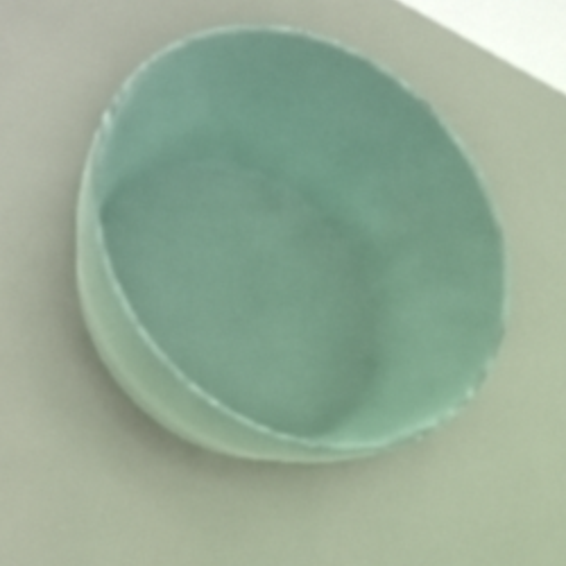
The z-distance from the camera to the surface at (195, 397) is 131 cm.
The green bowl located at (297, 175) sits 141 cm from the camera.
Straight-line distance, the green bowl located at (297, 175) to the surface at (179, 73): 6 cm.
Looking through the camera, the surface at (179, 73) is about 137 cm away.
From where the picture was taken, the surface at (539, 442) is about 143 cm away.
